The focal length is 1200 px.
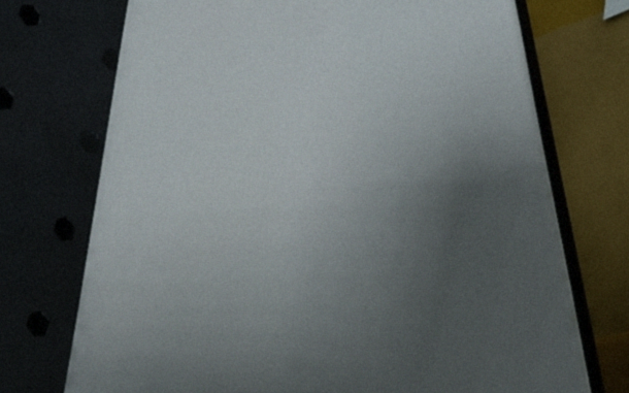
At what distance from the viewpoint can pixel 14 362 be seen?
0.939 ft

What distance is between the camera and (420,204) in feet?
0.274

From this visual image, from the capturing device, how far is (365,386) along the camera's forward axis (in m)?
0.074

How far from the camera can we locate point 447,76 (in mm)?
92

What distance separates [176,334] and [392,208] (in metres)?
0.017

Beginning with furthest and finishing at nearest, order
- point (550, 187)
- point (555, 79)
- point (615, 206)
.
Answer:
point (555, 79) > point (615, 206) > point (550, 187)

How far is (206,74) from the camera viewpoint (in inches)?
3.69

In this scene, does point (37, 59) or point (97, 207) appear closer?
point (97, 207)

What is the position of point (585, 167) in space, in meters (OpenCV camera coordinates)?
(0.061, -0.006, 0.269)

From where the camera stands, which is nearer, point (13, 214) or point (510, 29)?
point (510, 29)

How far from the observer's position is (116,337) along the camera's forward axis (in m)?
0.078

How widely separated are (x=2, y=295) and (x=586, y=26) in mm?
154

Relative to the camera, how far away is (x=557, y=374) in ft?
0.241

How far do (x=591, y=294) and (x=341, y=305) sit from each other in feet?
0.608

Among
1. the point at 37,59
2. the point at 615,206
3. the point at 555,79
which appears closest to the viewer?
the point at 615,206

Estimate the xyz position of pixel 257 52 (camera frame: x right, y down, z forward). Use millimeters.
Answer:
(-5, -11, 95)

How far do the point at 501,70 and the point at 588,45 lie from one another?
202mm

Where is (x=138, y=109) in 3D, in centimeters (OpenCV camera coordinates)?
(-1.3, -0.7, 9.2)

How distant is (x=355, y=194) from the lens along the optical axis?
85 mm

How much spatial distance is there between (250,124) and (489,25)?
0.022 metres

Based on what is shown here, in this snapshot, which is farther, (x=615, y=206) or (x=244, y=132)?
(x=615, y=206)

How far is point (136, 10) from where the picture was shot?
9.9cm
